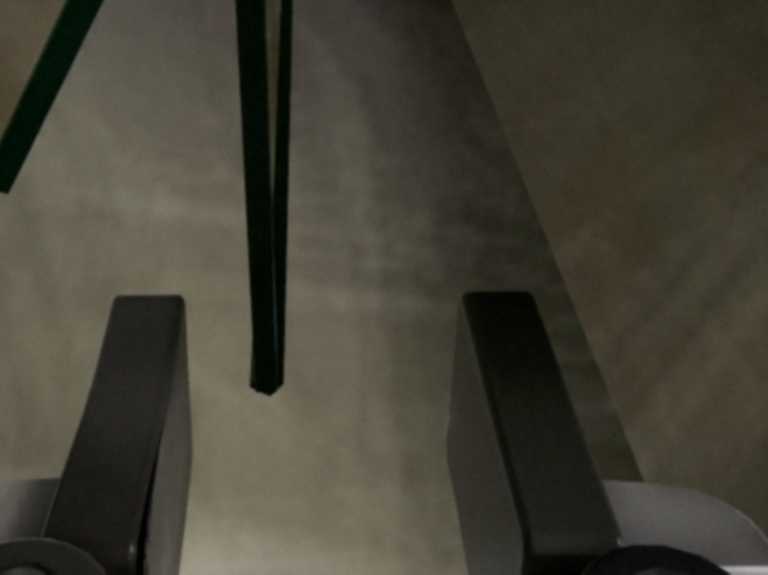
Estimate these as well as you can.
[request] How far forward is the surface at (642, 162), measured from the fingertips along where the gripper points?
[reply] approximately 26 cm
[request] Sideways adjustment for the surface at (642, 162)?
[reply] right by 12 cm
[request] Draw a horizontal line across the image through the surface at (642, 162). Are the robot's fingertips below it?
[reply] yes
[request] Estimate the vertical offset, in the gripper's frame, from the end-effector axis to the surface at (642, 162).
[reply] down by 9 cm
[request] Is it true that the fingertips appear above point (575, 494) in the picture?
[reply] yes
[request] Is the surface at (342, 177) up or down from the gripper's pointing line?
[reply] down
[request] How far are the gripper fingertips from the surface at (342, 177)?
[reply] approximately 24 cm
